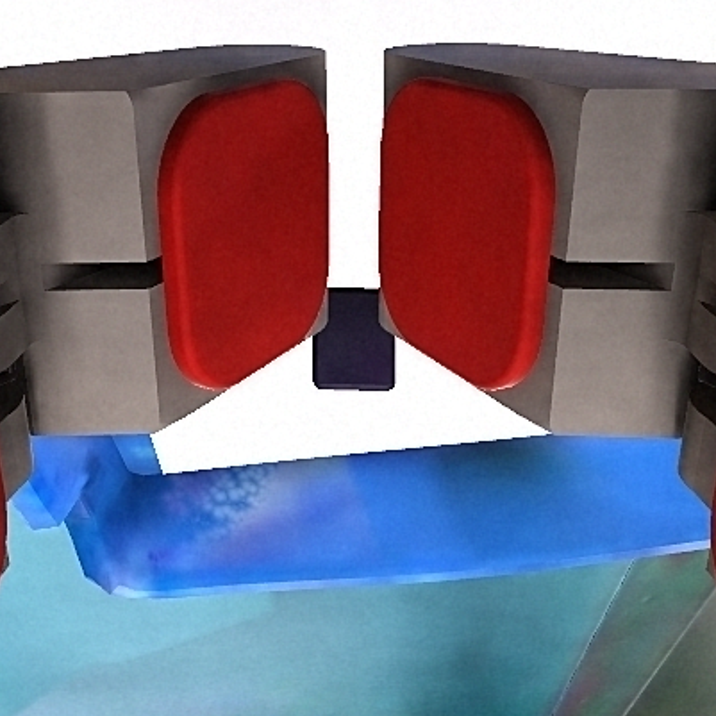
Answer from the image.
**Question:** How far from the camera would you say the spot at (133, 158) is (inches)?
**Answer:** Roughly 3.7 in.

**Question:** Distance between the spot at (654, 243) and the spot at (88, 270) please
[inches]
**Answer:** That's roughly 2.2 in.

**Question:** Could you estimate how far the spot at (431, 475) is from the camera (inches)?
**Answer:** The spot at (431, 475) sits about 11.6 in away.

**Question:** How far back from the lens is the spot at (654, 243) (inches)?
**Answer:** Close to 3.8 in.

